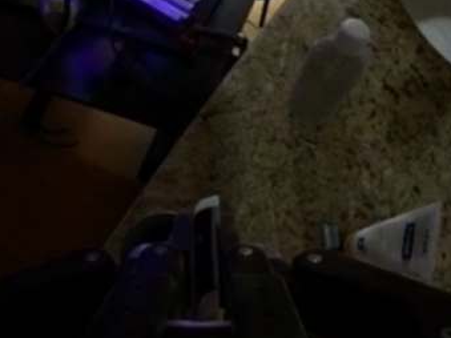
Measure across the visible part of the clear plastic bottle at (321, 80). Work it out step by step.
Physical span: about 5.5 cm
Edges: (300, 67), (347, 95)
Apparent span = sqrt((347 - 300)^2 + (95 - 67)^2) = 55 px
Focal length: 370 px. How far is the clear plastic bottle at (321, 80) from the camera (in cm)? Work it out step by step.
Depth = focal length * physical span / apparent span = 370 * 5.5 / 55 = 37.0 cm
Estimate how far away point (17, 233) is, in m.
1.237
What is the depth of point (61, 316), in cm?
9.0
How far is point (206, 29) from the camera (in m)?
0.569
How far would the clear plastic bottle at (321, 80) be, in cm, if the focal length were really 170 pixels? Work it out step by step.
Depth = focal length * physical span / apparent span = 170 * 5.5 / 55 = 17.0 cm
